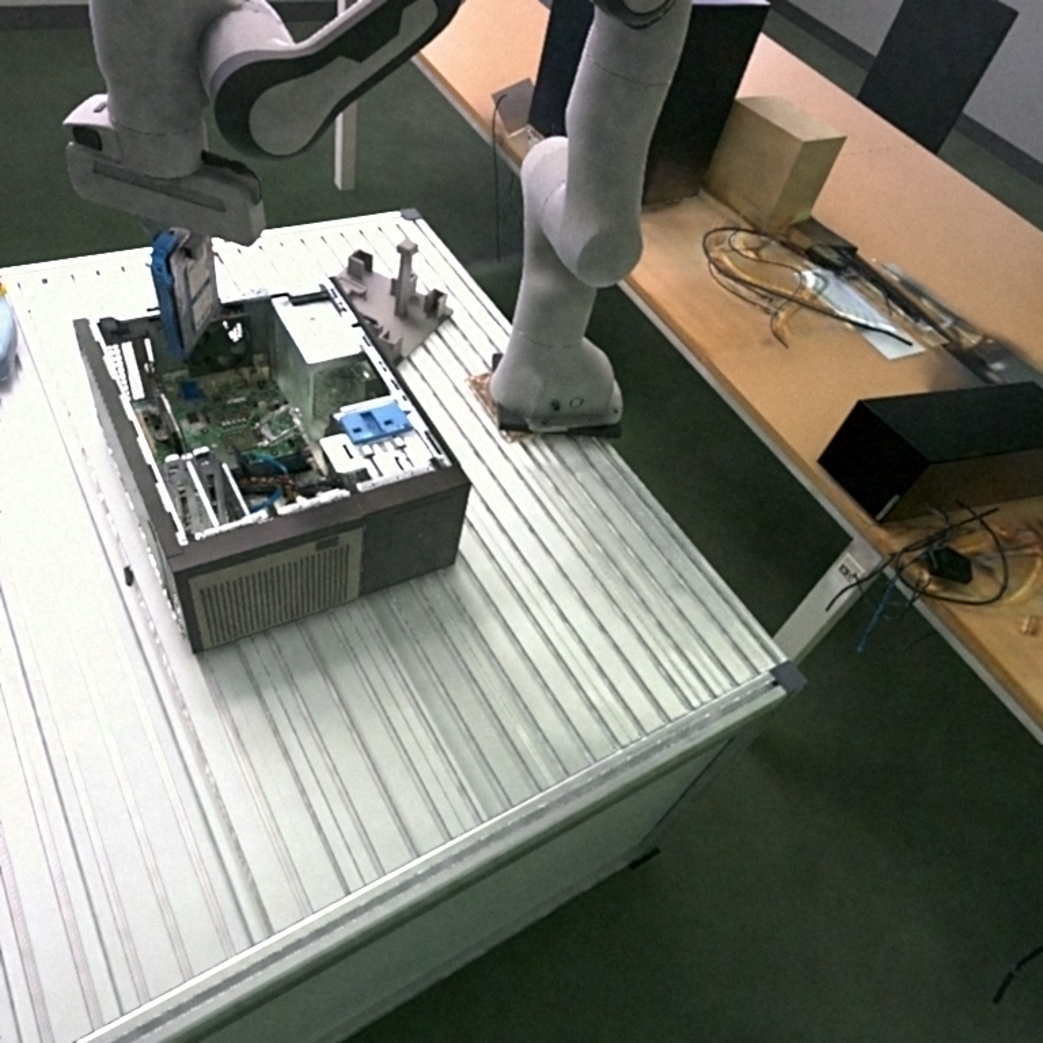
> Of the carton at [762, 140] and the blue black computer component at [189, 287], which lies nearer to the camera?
The blue black computer component
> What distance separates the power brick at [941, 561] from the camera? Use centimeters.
137cm
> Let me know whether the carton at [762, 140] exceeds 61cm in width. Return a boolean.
False
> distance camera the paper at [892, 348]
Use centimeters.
180cm
